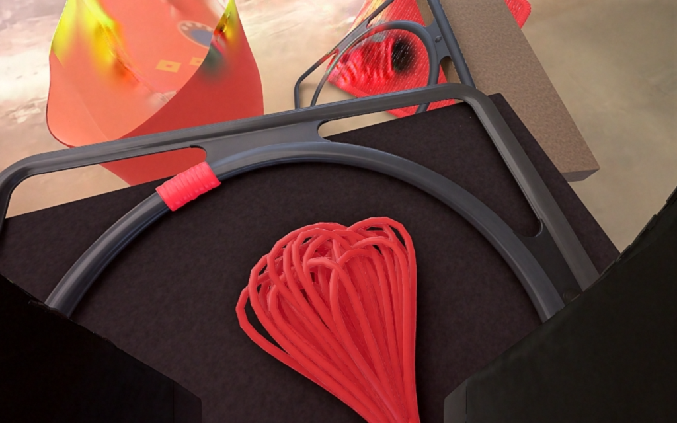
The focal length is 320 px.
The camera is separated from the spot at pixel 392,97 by 0.222 m.
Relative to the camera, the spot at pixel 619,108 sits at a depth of 0.693 m.
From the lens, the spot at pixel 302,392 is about 0.149 m away.
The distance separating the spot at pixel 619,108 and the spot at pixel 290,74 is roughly 0.724 m.
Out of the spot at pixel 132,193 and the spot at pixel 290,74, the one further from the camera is the spot at pixel 290,74.
